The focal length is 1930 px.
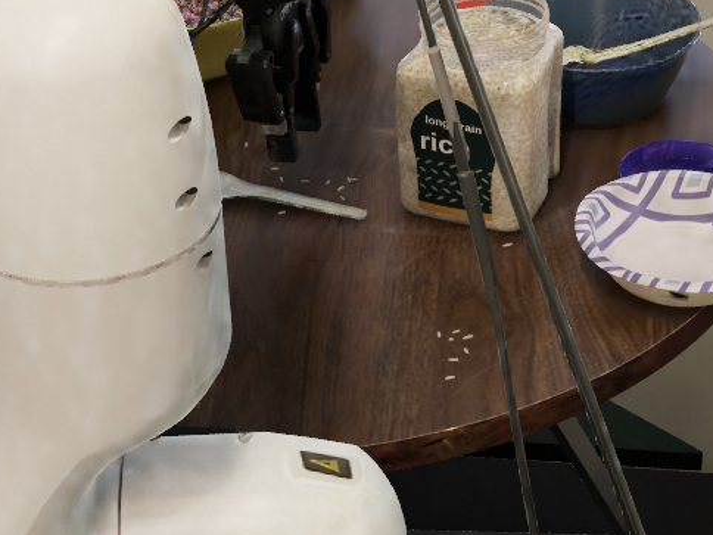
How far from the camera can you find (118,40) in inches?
28.36

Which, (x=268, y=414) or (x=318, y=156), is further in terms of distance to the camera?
(x=318, y=156)

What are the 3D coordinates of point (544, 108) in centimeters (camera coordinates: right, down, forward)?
(13.1, -11.1, 134.1)

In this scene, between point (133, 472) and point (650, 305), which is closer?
point (133, 472)

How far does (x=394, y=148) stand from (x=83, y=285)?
0.734 meters

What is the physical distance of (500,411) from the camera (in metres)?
1.197

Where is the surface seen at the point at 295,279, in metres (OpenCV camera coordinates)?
(-0.042, 0.008, 1.328)

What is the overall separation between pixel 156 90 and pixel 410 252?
629 millimetres

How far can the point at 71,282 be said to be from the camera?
754mm

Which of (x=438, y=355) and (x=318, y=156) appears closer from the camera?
(x=438, y=355)

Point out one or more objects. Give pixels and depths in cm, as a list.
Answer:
- utensil [573, 52]: 151.4 cm
- spoon [232, 184]: 142.8 cm

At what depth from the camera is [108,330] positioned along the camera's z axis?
0.769 m

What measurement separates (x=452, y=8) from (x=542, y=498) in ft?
3.508

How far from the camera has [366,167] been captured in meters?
1.449

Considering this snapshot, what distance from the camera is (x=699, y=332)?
1288mm

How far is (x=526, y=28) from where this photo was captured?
1.350 meters

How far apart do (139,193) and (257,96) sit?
22.60 inches

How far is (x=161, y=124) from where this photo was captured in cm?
73.9
